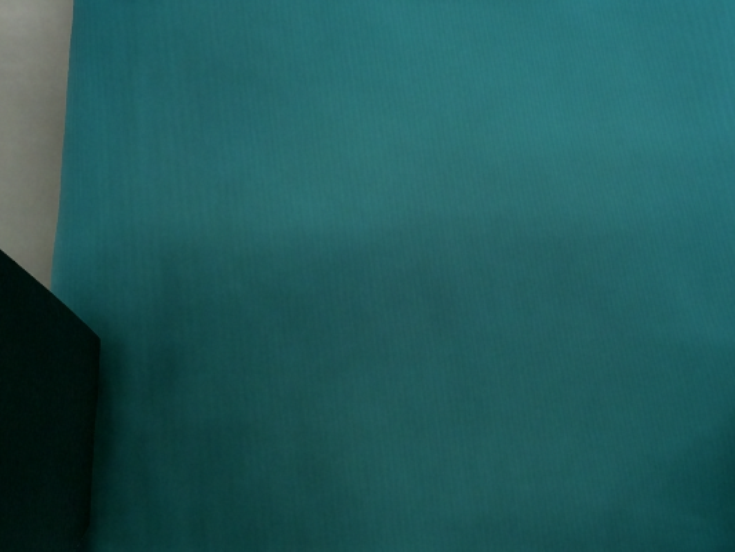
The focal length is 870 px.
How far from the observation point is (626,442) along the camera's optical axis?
4.02 inches

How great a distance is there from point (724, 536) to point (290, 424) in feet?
0.17

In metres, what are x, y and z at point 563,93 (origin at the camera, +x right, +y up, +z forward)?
(0.024, 0.023, 0.108)

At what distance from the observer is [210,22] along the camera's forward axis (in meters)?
0.11

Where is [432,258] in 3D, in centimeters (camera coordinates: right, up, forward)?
(0.8, 0.2, 10.4)

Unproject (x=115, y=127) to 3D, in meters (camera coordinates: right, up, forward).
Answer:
(-0.030, 0.018, 0.105)

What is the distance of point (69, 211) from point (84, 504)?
0.04 m

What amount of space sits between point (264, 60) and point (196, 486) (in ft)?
0.17

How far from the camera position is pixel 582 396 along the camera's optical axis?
0.10 metres

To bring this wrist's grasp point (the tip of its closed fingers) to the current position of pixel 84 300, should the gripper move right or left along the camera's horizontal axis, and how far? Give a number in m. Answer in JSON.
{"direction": "left", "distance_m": 0.042}

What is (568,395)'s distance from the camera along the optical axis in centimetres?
10.3

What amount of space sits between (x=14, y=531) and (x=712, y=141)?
8.7cm

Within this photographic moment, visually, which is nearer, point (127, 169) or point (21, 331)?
point (21, 331)

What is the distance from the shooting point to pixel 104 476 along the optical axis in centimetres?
9.6

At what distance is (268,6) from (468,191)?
0.03 meters

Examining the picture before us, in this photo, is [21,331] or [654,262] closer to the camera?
[21,331]

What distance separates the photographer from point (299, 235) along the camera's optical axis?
4.06 inches

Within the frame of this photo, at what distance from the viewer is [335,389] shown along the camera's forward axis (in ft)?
0.33

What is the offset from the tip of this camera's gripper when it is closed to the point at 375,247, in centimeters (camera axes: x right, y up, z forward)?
(-0.8, 1.0, 0.2)

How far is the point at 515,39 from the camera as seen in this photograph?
0.357ft

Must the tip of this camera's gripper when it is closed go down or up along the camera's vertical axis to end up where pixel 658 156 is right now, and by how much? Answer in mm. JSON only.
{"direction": "up", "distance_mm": 21}

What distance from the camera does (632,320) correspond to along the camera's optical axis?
0.10 m

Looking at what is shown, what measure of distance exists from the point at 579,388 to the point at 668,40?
0.04m

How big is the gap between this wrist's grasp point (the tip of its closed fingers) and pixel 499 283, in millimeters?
9
